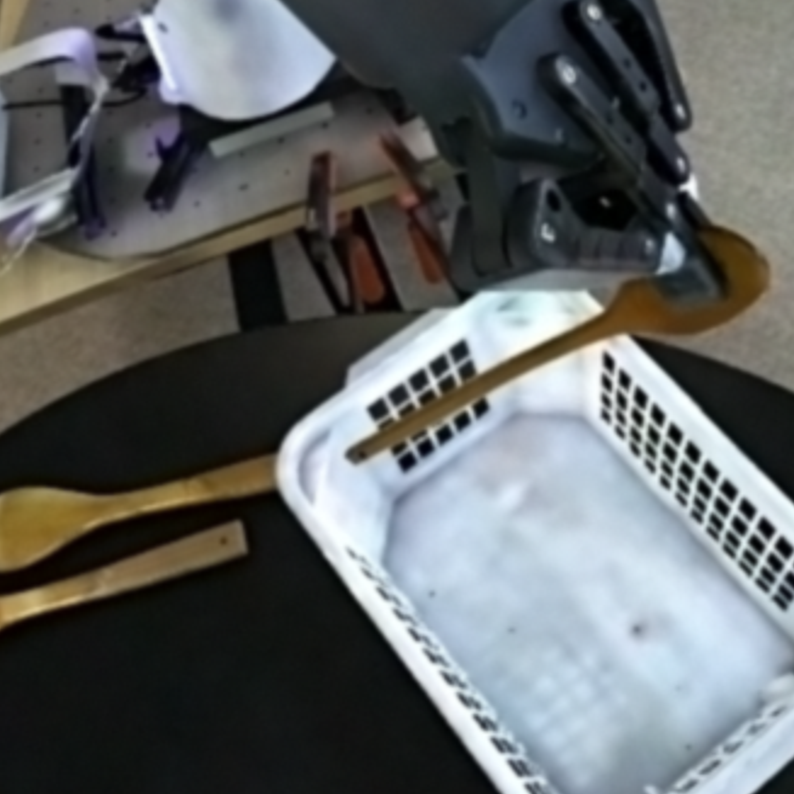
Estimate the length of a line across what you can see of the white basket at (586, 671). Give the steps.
Actual span: about 19.0 cm
Edge pixels: (417, 679), (733, 446)
Span in pixels = sqrt((733 - 417)^2 + (679 - 446)^2) = 393 px
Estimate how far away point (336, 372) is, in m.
0.66
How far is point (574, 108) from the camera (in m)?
0.24
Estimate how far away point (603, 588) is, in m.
0.56
